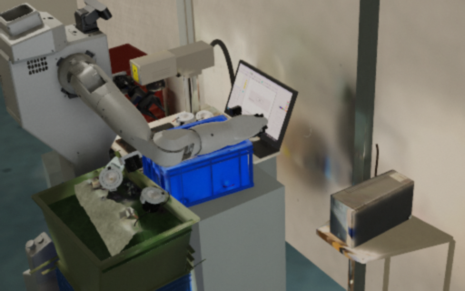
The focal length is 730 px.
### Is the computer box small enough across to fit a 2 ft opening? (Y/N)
Y

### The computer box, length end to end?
around 1.2 ft

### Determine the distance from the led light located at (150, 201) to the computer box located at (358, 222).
around 2.6 ft

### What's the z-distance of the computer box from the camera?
around 9.1 ft

